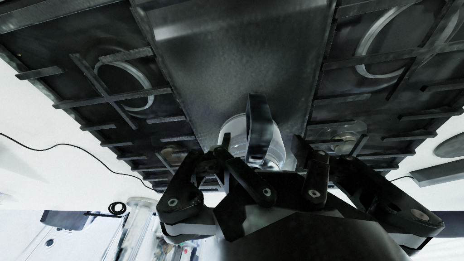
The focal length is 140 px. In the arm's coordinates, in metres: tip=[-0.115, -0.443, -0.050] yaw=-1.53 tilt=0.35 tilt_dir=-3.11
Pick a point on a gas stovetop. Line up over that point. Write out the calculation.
Gas stovetop: pixel (437, 30)
Where the gripper would land: (259, 132)
Gap right in the image ≈ 0.206 m
Gap up in the image ≈ 0.100 m
Image right, in the arm's axes = (cos(yaw), sin(yaw)) = (cos(-1.53), sin(-1.53)) = (0.041, -0.999)
Image up, in the arm's axes = (-sin(yaw), cos(yaw)) = (0.999, 0.041)
Move = gap right × image right + gap up × image up = 0.206 × (0.041, -0.999) + 0.100 × (0.999, 0.041) = (0.108, -0.202) m
Goal = tip + move = (-0.115, -0.443) + (0.108, -0.202) = (-0.007, -0.645) m
Length of the move = √(0.108² + (-0.202)²) = 0.229 m
Lined up to begin with (within 0.02 m)? 0.229 ≥ 0.02, so no
